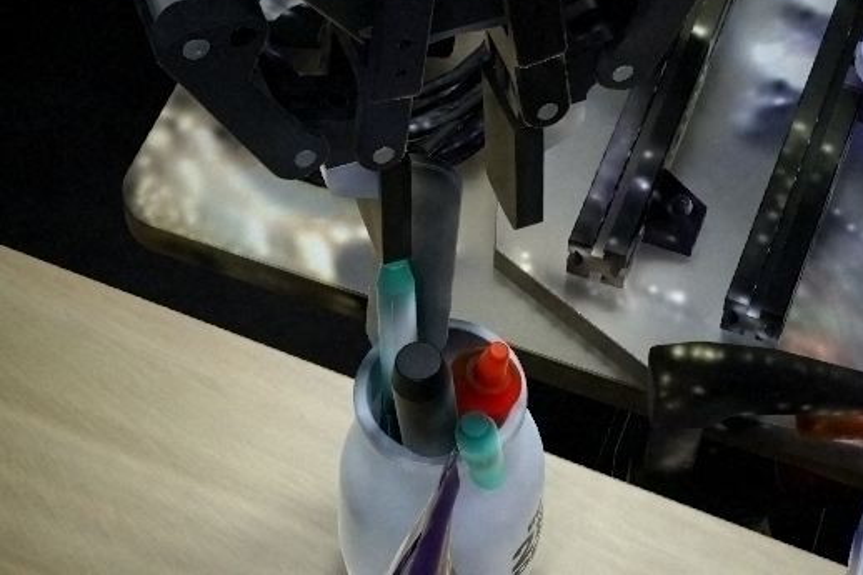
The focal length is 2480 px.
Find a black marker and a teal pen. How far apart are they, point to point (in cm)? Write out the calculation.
Black marker: pixel (415, 395), depth: about 67.9 cm
Teal pen: pixel (488, 477), depth: about 71.4 cm
Offset across the image: about 3.2 cm
Depth offset = 71.4 - 67.9 = 3.5 cm
Straight-line distance = sqrt(offset across the image^2 + depth offset^2) = sqrt(3.2^2 + 3.5^2) = 4.7 cm
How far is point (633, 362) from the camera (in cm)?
91.3
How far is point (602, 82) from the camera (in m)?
0.57
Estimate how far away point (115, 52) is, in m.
2.02
